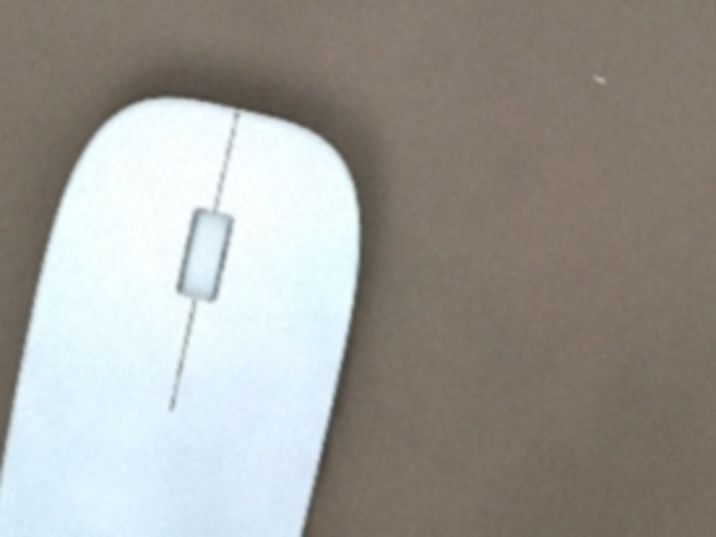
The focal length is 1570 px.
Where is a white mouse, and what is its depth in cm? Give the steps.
Position in the image: (123, 486)
Opposite edges: (23, 350), (327, 418)
Size in the image = sqrt((327 - 23)^2 + (418 - 350)^2) = 312 px
Real size: about 5.7 cm
Distance from the camera = focal length * real size / size in the image = 1570 * 5.7 / 312 = 28.7 cm
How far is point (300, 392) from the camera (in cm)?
28.8
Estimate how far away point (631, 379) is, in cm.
31.3
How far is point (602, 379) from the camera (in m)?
0.313
